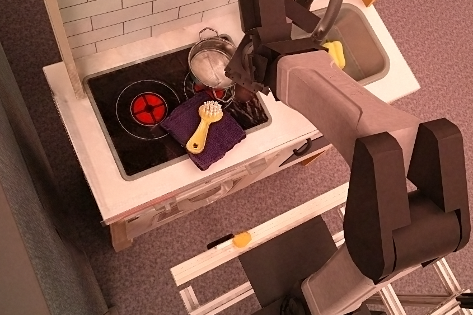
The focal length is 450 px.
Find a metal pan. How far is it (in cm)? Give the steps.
Pixel: (209, 67)
Endpoints: (199, 86), (232, 43)
Size in pixels = √((232 - 199)² + (86 - 43)²) = 54 px
Actual size ≈ 10.0 cm
Depth = focal length · actual size / size in pixels = 450 · 10.0 / 54 = 83.3 cm
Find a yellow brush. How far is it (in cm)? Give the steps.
Pixel: (209, 116)
Endpoints: (188, 151), (216, 101)
Size in pixels = √((216 - 188)² + (151 - 101)²) = 57 px
Actual size ≈ 9.6 cm
Depth = focal length · actual size / size in pixels = 450 · 9.6 / 57 = 75.8 cm
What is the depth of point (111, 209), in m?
0.701
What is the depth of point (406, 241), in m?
0.367
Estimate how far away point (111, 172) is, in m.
0.718
